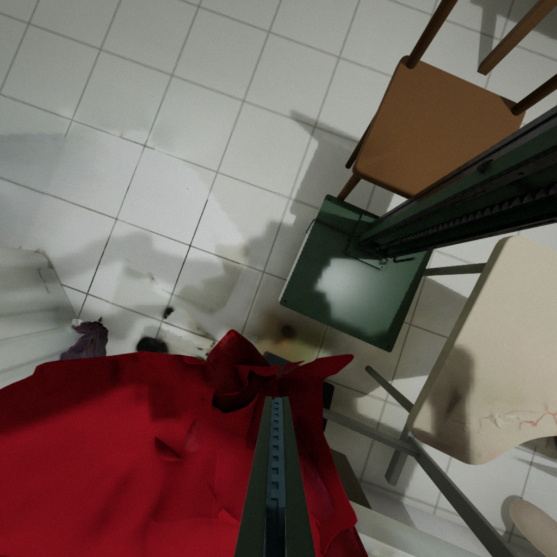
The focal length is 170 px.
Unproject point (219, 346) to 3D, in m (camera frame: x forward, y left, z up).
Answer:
(0.183, 0.064, -0.074)

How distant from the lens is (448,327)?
38.01 inches

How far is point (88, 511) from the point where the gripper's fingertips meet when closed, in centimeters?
19.8

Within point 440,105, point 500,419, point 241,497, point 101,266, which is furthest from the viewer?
point 101,266

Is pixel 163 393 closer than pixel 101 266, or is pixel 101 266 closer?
pixel 163 393

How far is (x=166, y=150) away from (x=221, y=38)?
749mm

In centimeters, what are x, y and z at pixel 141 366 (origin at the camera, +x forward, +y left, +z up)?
(19.4, 15.8, -10.1)

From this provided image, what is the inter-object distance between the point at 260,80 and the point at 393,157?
1033 millimetres

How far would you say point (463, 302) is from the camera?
38.23 inches

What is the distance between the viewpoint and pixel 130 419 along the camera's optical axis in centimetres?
17.2

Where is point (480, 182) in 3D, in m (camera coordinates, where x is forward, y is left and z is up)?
(0.268, -0.320, 0.152)

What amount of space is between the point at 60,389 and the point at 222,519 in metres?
0.176

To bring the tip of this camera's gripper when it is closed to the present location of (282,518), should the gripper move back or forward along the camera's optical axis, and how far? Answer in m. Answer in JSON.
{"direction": "back", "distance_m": 0.046}

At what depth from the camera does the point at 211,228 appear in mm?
964

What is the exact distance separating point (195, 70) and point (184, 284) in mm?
1251

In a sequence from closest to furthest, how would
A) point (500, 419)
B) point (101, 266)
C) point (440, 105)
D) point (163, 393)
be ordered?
1. point (163, 393)
2. point (500, 419)
3. point (440, 105)
4. point (101, 266)

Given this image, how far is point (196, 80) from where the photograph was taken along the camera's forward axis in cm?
98.9

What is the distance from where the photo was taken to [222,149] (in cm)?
97.9

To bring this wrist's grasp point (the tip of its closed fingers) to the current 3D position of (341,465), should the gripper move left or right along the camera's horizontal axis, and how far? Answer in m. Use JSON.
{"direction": "right", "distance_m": 0.128}

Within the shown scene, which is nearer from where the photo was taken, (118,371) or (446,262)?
(118,371)

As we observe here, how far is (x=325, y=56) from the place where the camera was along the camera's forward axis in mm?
1005

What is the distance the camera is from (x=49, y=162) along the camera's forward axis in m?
0.963

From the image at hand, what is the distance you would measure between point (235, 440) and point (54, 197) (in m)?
1.586

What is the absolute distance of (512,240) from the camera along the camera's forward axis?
0.492m

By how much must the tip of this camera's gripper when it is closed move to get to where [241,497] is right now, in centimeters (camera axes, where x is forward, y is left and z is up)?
(5.1, 3.0, -10.6)

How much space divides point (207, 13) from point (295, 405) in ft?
6.395

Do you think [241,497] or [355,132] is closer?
[241,497]
